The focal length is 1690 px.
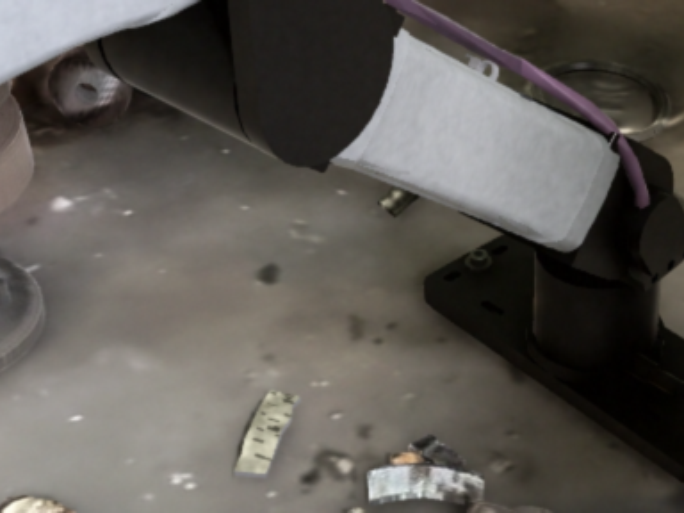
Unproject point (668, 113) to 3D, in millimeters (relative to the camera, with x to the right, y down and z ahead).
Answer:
(203, -89, 1045)

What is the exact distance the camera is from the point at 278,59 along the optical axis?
52.6 cm

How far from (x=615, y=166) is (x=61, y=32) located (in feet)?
1.057

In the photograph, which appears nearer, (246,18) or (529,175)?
(246,18)

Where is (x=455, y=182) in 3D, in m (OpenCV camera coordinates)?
(0.045, -0.029, 0.664)

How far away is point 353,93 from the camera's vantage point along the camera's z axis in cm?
56.1

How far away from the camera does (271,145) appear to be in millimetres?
540

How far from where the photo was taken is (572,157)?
71.6cm

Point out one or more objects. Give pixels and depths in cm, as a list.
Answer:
- ring (647, 79): 107.6 cm

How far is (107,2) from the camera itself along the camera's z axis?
1.615 ft

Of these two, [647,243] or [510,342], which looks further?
[510,342]

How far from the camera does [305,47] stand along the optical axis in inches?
21.00

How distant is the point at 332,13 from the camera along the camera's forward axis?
53.7 cm

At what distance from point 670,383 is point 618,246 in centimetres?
8.7

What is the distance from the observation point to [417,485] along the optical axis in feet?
2.594

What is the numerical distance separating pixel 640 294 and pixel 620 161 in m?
0.095

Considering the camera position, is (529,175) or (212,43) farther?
(529,175)

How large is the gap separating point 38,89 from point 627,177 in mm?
485
